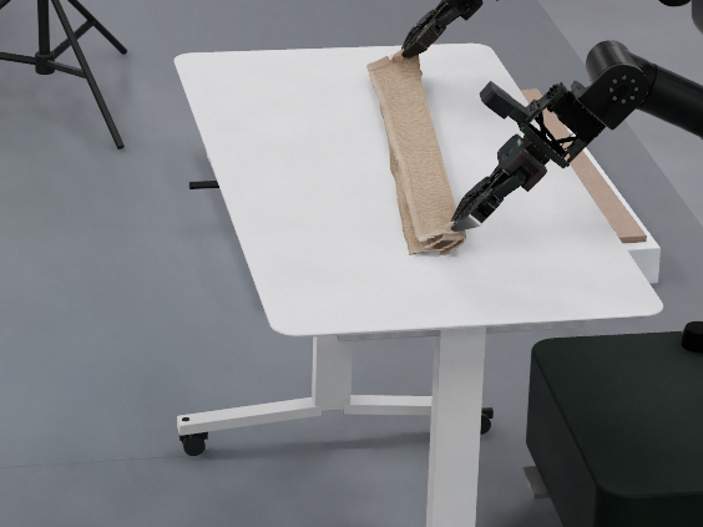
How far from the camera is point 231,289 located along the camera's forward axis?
595.0cm

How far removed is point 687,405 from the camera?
479.2 centimetres

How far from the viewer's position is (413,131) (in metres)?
4.64

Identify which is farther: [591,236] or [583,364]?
[583,364]

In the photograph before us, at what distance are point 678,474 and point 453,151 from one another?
2.193 ft

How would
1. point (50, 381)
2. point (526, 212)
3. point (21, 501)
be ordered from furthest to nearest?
point (50, 381) → point (21, 501) → point (526, 212)

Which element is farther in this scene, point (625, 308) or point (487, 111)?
point (487, 111)

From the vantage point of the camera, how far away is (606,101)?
408.0 cm

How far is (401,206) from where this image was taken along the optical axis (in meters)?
4.39

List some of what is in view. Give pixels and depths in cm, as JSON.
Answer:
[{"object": "long brown towel", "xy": [420, 167], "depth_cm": 449.6}]

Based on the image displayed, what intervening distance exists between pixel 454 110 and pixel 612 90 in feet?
2.51

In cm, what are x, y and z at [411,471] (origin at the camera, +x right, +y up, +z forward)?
(11.6, -40.1, 522.3)

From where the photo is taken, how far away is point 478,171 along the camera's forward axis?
4.55 meters

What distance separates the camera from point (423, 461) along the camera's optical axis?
5.26 m

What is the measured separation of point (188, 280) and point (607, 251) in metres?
1.88

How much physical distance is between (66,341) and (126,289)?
11.05 inches

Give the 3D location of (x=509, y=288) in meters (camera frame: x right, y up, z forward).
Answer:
(0.240, -0.038, 4.135)

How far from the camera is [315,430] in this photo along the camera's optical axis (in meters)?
5.37
